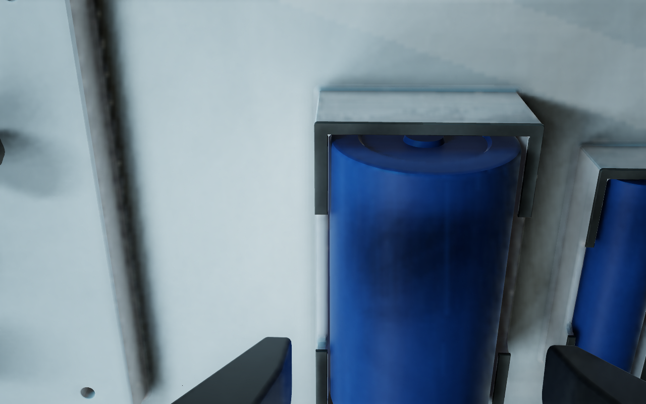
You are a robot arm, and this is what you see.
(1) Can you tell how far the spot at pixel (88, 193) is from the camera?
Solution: Approximately 0.134 meters
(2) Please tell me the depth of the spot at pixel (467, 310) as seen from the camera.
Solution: Approximately 0.116 meters
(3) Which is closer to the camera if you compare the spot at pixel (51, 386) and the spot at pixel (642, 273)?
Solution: The spot at pixel (642, 273)
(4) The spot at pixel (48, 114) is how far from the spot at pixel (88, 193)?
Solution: Approximately 0.017 meters
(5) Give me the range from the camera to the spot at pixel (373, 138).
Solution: Approximately 0.119 meters
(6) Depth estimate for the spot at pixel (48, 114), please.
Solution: Approximately 0.127 meters
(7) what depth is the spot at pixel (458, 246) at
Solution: Approximately 0.109 meters
